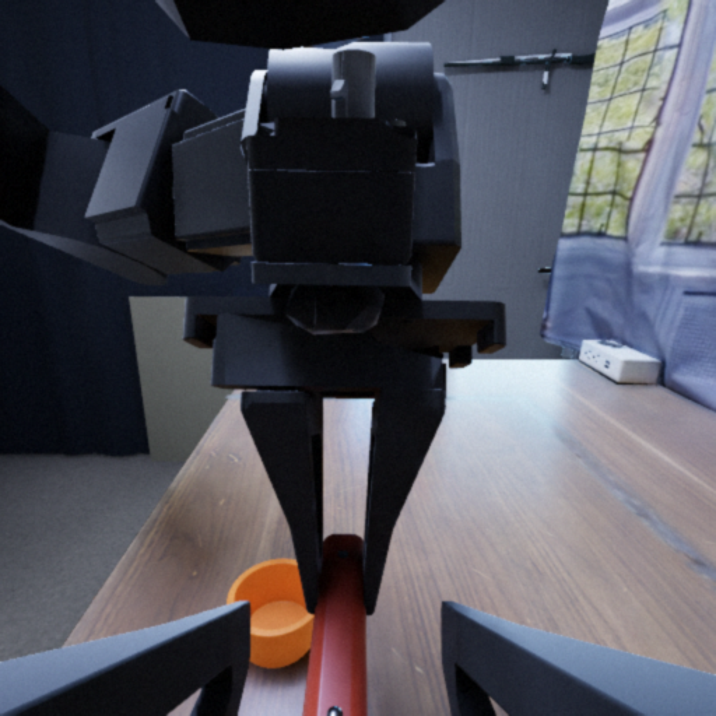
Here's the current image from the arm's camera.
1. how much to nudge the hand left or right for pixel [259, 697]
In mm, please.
53 millimeters to the left
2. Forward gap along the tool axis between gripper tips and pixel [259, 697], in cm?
roughly 14.8 centimeters
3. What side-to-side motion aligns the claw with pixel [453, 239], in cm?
3.4 centimeters to the right
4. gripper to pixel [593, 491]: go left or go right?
right
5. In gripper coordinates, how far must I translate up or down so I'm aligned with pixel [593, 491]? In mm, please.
65 millimeters down
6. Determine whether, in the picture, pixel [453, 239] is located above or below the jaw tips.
above
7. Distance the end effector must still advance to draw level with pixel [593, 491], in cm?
roughly 34.8 centimeters
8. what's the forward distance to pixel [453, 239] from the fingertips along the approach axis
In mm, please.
roughly 36 millimeters
